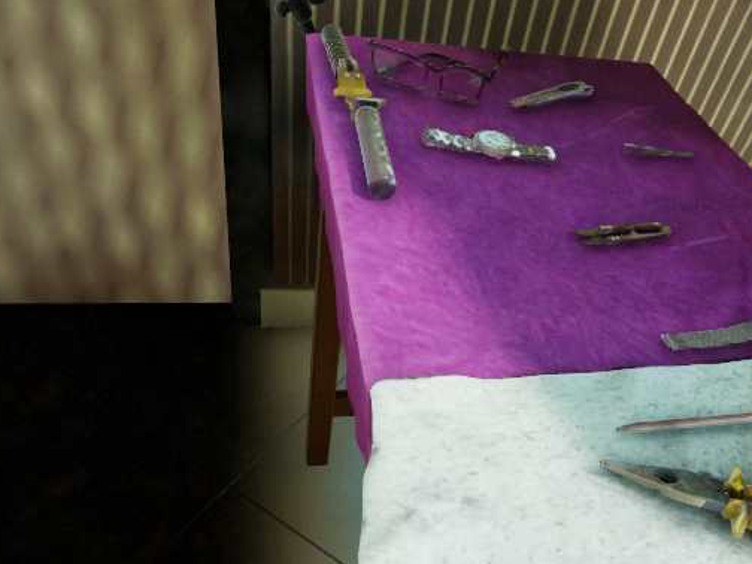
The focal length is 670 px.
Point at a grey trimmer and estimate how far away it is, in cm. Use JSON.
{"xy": [385, 178], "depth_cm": 52.7}
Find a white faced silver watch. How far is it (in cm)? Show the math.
Position in the image: (517, 151)
Opposite edges: (425, 131), (555, 156)
Apparent span = √((555 - 425)² + (156 - 131)²) = 132 px
Physical span ≈ 12.3 cm
Depth = focal length · physical span / apparent span = 670 · 12.3 / 132 = 62.4 cm
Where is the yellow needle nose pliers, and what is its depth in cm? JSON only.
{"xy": [707, 488], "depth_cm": 36.9}
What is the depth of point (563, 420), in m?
0.406
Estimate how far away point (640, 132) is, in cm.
70.9
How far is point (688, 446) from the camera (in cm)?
40.7
